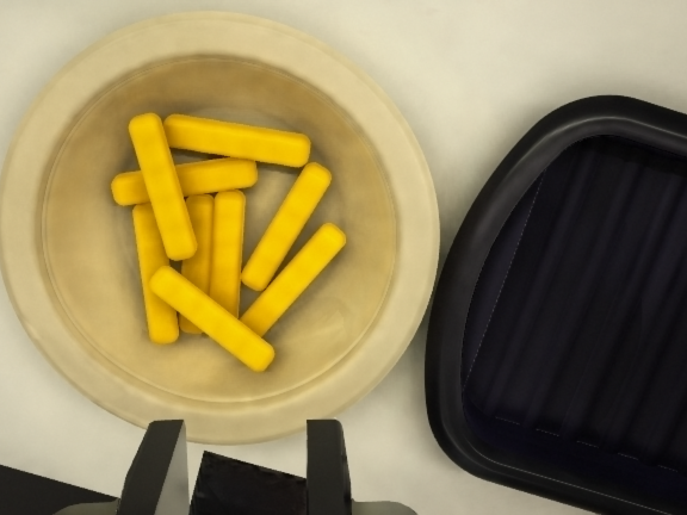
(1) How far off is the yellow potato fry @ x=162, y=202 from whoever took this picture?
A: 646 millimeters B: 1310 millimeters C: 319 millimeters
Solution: C
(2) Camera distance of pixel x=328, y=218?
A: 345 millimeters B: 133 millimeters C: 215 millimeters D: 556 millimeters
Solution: A
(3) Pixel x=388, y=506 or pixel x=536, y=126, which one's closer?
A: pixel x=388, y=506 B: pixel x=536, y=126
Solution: A
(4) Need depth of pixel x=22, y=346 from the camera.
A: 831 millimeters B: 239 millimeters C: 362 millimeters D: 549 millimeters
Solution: C
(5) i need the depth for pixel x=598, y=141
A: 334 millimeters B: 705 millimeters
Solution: A
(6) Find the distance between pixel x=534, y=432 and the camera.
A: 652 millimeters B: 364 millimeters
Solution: B
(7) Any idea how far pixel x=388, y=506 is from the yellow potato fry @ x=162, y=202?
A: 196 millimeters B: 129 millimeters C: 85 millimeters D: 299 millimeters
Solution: A
